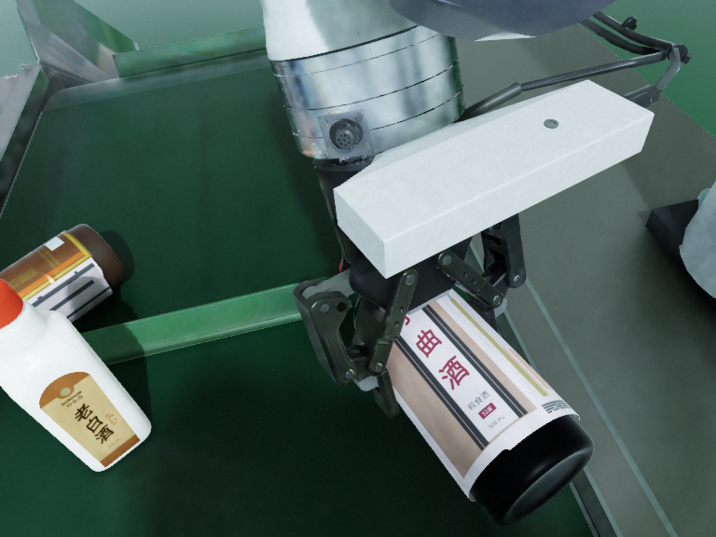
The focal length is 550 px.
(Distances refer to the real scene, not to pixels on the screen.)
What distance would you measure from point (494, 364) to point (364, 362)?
74mm

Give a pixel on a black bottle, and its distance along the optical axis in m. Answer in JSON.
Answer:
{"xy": [516, 424], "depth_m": 0.278}

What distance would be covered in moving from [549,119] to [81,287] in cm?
45.3

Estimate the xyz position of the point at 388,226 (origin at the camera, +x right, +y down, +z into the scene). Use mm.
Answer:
(10, -15, 190)

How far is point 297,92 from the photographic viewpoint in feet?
0.802

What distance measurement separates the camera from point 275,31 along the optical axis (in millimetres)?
238

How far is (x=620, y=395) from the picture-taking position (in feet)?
1.379

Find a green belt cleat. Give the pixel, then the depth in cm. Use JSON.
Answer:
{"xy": [218, 45], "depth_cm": 95.0}

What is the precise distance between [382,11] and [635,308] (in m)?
0.369

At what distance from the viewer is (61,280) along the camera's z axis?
0.505 metres

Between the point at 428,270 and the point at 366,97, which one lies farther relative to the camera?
the point at 428,270

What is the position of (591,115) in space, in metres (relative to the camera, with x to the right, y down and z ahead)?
(0.097, -0.063, 0.227)

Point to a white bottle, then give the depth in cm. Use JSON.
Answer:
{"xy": [89, 424], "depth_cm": 39.9}

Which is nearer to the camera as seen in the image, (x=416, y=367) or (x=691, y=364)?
(x=416, y=367)

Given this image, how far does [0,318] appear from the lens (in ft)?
1.075

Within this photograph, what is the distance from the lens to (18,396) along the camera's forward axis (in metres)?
0.351

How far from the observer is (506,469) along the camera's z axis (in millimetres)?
273

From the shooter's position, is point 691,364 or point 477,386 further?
point 691,364

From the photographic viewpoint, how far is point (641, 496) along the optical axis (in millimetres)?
355

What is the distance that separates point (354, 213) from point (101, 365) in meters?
0.277
